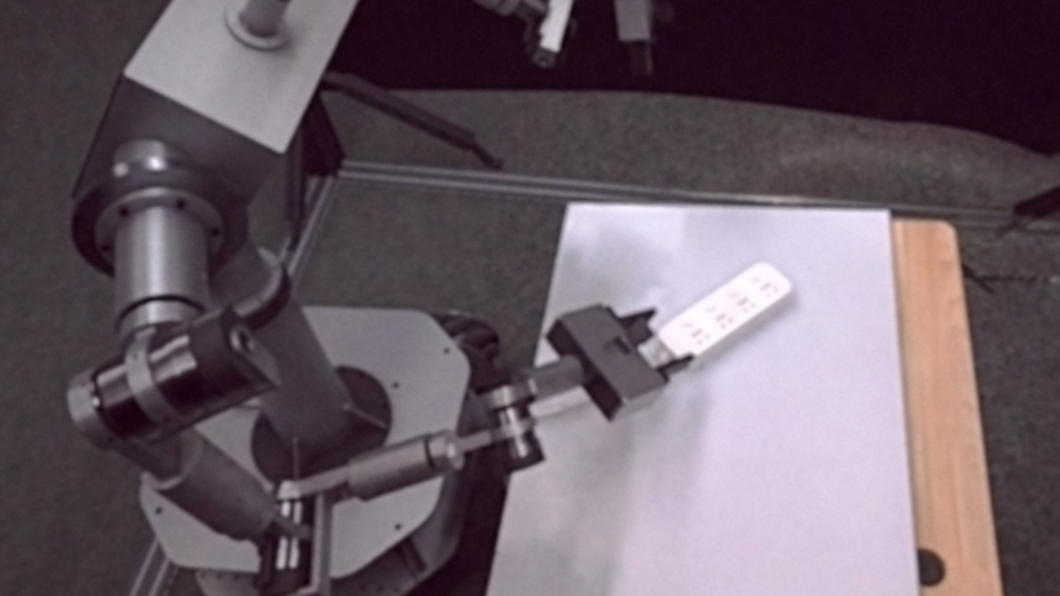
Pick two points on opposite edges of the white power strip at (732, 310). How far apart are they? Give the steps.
Actual size ≈ 21.8 cm
Endpoints: (662, 360), (783, 275)
Size in pixels = √((783 - 662)² + (360 - 275)²) = 148 px
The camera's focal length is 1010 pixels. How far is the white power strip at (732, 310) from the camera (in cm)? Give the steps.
Distance = focal length × actual size / size in pixels = 1010 × 21.8 / 148 = 148.8 cm
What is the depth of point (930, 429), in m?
1.32
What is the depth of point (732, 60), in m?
2.68
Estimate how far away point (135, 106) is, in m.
1.02
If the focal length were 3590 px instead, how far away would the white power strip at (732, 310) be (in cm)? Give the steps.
Distance = focal length × actual size / size in pixels = 3590 × 21.8 / 148 = 528.8 cm
